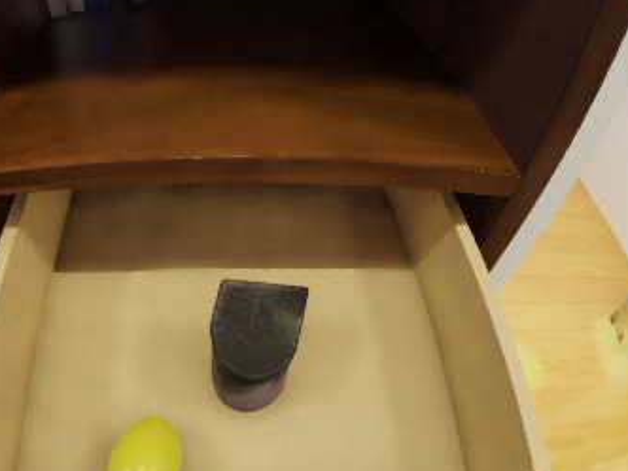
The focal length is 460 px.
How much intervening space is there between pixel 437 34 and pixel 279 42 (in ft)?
0.44

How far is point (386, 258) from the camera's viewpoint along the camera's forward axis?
1.216 ft

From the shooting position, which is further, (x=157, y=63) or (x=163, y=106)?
(x=157, y=63)

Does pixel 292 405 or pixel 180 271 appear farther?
pixel 180 271

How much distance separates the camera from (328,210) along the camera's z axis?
1.296 feet

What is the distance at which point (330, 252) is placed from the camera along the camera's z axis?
1.192 feet

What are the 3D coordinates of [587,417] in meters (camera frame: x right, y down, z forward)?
(1.033, 0.585, 1.416)

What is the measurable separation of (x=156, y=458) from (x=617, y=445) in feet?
5.90

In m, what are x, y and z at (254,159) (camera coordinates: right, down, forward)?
(-0.029, -0.039, 0.234)

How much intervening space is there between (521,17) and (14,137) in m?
0.31

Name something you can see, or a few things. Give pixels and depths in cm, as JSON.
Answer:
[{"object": "yellow green egg-shaped toy", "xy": [137, 460], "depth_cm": 19.5}, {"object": "small dark container", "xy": [246, 366], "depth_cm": 22.9}]

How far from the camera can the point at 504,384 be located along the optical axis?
240mm

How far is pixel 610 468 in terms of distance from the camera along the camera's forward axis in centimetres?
129.5

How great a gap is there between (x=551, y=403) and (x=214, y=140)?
160.7cm

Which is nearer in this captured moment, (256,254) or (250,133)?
(250,133)

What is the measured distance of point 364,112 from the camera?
11.03 inches

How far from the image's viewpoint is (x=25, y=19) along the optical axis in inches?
11.73

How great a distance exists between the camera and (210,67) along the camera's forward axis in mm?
294
